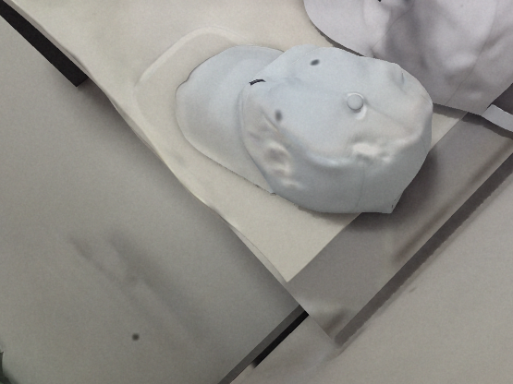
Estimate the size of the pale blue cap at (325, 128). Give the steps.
True size ≈ 27.6 cm
Edge pixels: (176, 89), (426, 155)
Size in pixels = sqrt((426 - 176)^2 + (155 - 89)^2) = 259 px
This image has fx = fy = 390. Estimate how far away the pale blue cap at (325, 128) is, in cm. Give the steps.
Depth = focal length * true size / size in pixels = 390 * 27.6 / 259 = 41.6 cm
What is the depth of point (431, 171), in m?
0.461
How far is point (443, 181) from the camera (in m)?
0.459
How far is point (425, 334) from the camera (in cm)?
31.1
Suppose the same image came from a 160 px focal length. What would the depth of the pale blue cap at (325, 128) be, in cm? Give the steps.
Depth = focal length * true size / size in pixels = 160 * 27.6 / 259 = 17.1 cm
